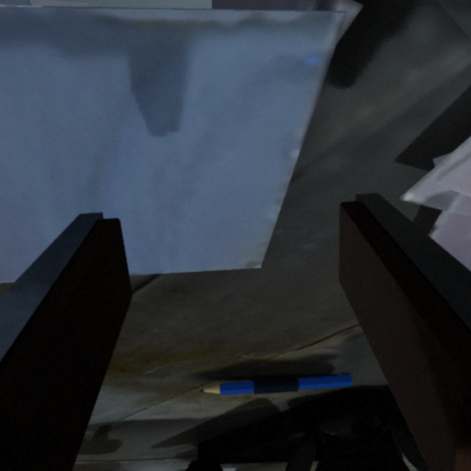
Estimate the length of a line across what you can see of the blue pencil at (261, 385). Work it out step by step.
Actual size ≈ 12.4 cm
Edges: (200, 390), (352, 379)
Apparent size = √((352 − 200)² + (390 − 379)²) = 152 px
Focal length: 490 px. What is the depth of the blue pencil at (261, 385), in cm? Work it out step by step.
Distance from the camera = focal length × actual size ÷ apparent size = 490 × 12.4 ÷ 152 = 40.0 cm
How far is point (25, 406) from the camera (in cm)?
4.2
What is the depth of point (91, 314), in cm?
6.2
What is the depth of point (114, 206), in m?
0.145
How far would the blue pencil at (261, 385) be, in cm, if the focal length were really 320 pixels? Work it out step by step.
Distance from the camera = focal length × actual size ÷ apparent size = 320 × 12.4 ÷ 152 = 26.1 cm
